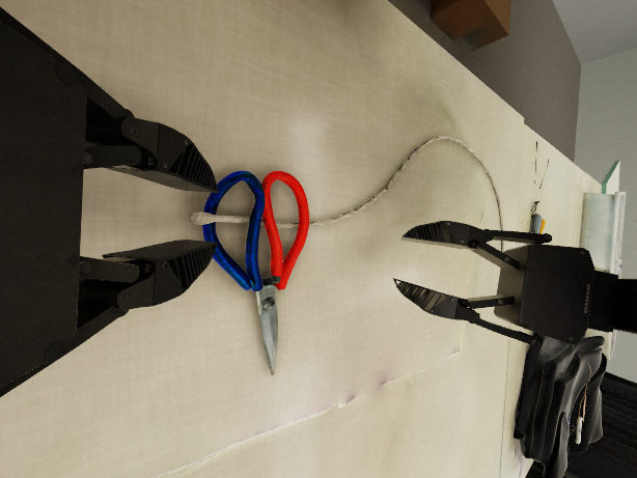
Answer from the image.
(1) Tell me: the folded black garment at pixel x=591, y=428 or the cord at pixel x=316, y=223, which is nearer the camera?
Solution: the cord
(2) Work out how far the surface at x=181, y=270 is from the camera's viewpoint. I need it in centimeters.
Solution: about 13.7 centimeters
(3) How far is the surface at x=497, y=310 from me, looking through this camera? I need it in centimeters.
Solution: about 28.6 centimeters
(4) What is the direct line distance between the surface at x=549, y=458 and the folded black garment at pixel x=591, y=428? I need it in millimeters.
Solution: about 478 millimeters
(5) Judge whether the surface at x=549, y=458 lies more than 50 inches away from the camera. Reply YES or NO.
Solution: NO
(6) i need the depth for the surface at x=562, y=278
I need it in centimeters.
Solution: about 24.1 centimeters
